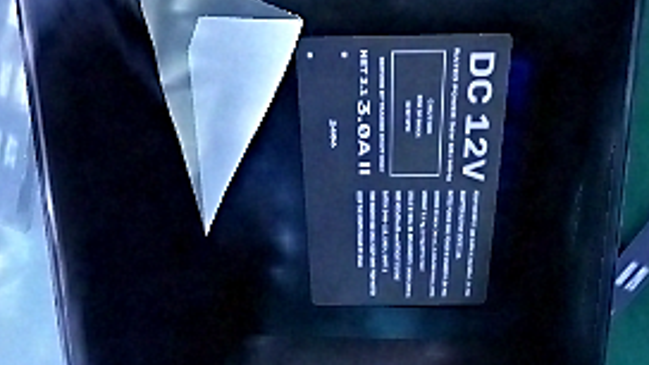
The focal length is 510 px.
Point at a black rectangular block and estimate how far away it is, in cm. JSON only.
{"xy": [402, 134], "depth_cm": 12.4}
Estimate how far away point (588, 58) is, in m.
0.126
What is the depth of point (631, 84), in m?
0.089
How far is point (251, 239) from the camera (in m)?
0.158
